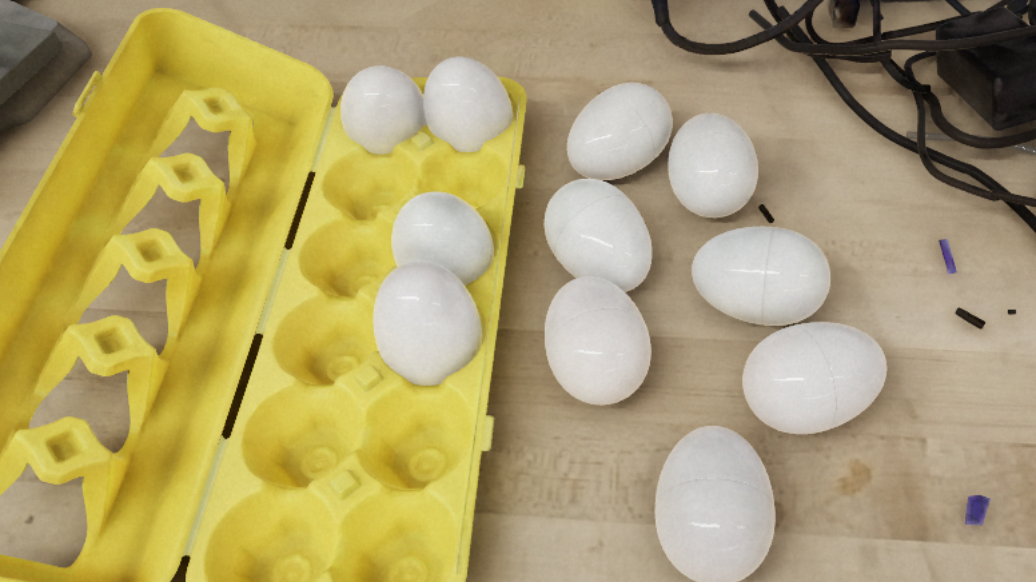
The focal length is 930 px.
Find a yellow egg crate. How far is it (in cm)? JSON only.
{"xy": [321, 411], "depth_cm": 39.8}
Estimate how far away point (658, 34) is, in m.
0.585
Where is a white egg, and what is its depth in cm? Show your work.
Position in the image: (419, 346)
Endpoints: (389, 273), (457, 370)
Size in the image = sqrt((457 - 389)**2 + (370 - 273)**2) = 118 px
Physical size ~ 5.0 cm
Distance from the camera = focal length * physical size / size in the image = 930 * 5.0 / 118 = 39.4 cm
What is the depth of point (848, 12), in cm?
57.0
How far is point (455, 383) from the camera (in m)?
0.384
